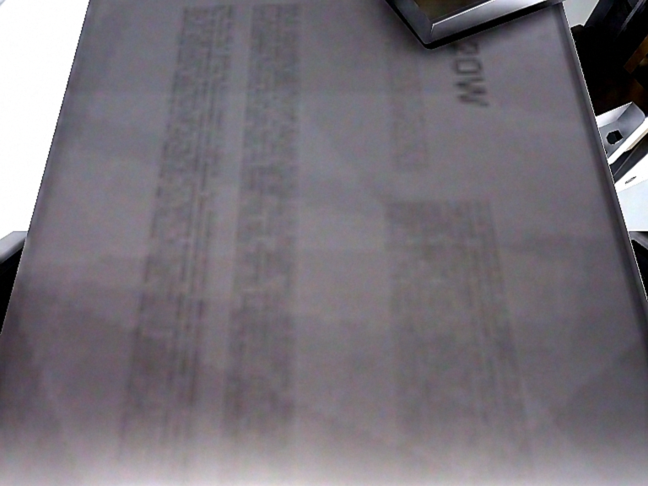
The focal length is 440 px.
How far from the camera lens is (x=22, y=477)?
49 millimetres

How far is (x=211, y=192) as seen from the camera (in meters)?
0.062

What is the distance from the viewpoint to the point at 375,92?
0.222 ft

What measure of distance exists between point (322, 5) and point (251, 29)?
0.013 meters

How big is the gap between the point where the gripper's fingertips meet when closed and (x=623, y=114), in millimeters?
109

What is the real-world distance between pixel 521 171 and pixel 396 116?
0.064 ft

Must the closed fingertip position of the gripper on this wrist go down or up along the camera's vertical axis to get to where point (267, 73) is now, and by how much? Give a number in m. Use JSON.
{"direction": "up", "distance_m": 0.036}

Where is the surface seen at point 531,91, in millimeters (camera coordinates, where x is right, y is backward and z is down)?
(31, -67, -23)

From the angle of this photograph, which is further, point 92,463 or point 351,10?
point 351,10

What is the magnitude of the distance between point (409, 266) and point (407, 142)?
1.9 centimetres

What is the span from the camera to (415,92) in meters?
0.067

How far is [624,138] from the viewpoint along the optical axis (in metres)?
0.129

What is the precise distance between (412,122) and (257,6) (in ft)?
0.113

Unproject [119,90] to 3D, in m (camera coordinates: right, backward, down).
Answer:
(-0.032, -0.070, -0.024)

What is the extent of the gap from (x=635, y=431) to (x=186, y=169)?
6.4cm

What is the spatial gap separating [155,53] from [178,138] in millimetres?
18

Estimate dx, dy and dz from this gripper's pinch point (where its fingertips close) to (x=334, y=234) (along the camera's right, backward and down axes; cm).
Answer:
(0.0, 1.5, -1.1)

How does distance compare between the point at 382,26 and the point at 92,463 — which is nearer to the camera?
the point at 92,463

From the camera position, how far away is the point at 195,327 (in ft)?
0.181

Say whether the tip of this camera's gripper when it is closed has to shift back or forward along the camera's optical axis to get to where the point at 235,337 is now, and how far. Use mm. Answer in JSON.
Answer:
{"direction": "back", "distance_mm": 19}

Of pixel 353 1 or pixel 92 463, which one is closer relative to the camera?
pixel 92 463

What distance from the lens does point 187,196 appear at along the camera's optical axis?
62mm

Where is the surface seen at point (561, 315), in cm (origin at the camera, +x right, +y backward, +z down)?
(2.9, -5.4, 0.9)

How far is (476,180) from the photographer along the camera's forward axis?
6.2 cm

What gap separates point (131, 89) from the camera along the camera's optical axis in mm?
70
